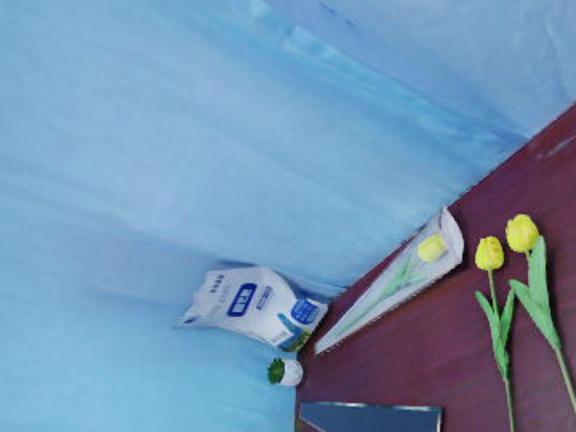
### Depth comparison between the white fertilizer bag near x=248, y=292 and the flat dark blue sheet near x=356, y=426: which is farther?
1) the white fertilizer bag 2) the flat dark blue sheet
1

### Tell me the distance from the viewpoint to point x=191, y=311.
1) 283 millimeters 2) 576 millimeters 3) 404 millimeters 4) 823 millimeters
4

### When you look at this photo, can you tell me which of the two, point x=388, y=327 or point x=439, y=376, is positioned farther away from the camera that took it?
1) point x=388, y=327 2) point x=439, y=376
1

